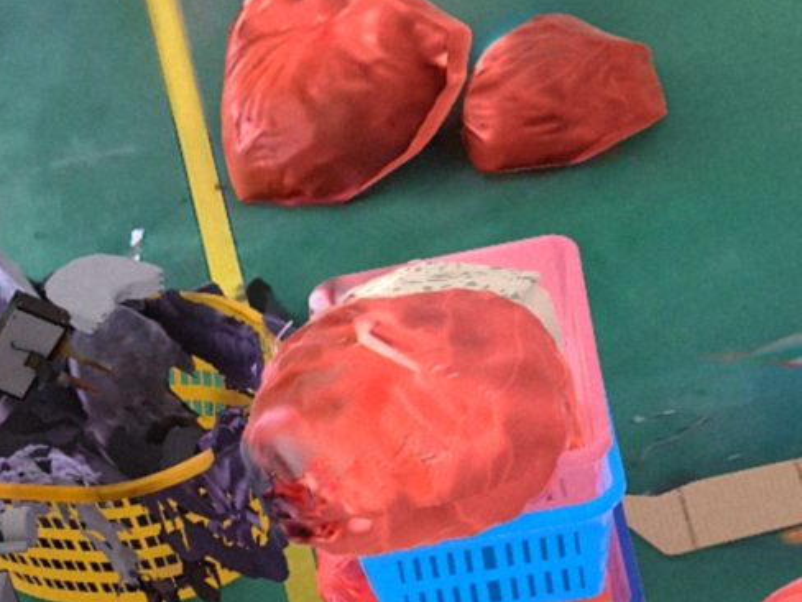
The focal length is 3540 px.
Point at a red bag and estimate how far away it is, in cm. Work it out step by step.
Location: (326, 53)
Opposite edges: (223, 82), (458, 92)
Size in the image = √((458 − 223)² + (92 − 82)²) = 235 px
Physical size ≈ 40.4 cm
Distance from the camera = focal length × physical size / size in the image = 3540 × 40.4 / 235 = 608.6 cm
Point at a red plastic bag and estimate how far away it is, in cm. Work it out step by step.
Location: (411, 463)
Opposite edges: (241, 454), (575, 383)
Size in the image = √((575 − 241)² + (454 − 383)²) = 341 px
Physical size ≈ 42.7 cm
Distance from the camera = focal length × physical size / size in the image = 3540 × 42.7 / 341 = 443.3 cm
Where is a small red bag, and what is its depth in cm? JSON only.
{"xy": [516, 99], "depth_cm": 577.2}
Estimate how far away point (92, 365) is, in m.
5.033
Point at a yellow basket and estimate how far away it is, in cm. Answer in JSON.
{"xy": [199, 463], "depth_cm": 493.8}
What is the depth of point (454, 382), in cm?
436.8
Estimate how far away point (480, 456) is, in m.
4.334
